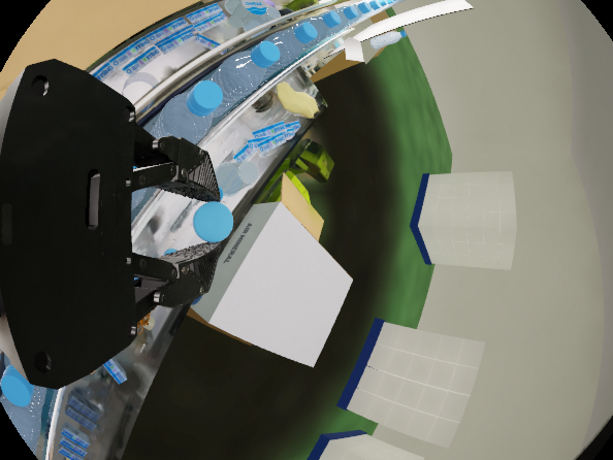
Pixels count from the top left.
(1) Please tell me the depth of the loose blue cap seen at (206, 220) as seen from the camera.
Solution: Approx. 0.179 m
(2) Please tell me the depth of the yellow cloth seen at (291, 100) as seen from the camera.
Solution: Approx. 0.592 m
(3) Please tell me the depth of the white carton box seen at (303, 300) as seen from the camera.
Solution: Approx. 0.511 m
